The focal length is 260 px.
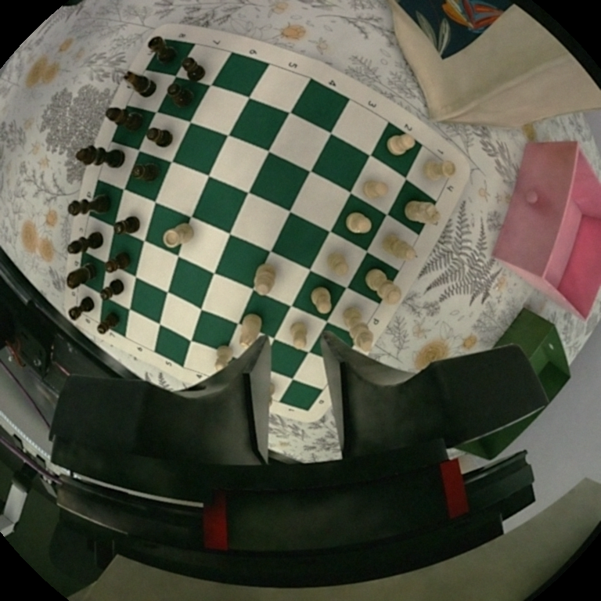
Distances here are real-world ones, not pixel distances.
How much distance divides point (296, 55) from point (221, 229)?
16.7cm

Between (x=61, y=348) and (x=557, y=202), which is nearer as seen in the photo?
(x=557, y=202)

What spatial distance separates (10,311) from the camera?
0.188 m

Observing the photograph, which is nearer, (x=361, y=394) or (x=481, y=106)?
(x=361, y=394)

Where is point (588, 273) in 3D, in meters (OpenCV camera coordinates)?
(0.383, -0.036, 0.193)

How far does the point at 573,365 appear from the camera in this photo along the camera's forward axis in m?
0.367

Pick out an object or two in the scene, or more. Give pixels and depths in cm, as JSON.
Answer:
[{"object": "dark king", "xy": [119, 160], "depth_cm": 16.4}, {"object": "pink box", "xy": [553, 225], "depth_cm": 14.8}]

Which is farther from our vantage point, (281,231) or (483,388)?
(281,231)

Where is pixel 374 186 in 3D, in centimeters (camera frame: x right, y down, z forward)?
(5.5, -8.4, 17.5)

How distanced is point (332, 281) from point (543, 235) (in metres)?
0.210

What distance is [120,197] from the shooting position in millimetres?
185

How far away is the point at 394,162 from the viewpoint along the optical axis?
7.51 inches

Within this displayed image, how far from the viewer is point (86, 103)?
14.3 centimetres

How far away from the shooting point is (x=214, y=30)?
0.432 ft

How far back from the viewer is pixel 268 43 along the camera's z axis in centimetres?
14.3

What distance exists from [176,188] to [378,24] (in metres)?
0.245

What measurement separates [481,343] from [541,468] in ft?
1.418

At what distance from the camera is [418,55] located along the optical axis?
14.0cm
